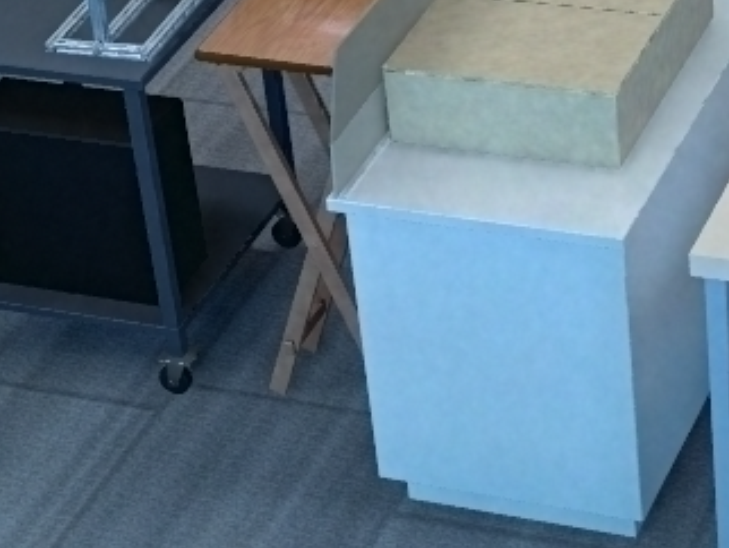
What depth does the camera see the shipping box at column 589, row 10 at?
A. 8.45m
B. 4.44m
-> B.
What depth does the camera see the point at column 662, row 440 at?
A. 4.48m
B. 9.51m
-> A.
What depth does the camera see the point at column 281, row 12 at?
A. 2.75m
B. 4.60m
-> B.
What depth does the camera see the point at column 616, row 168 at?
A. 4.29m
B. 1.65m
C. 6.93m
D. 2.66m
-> A.
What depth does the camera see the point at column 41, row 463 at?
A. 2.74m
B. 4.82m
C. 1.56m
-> B.
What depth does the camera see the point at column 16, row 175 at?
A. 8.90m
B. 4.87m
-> B.
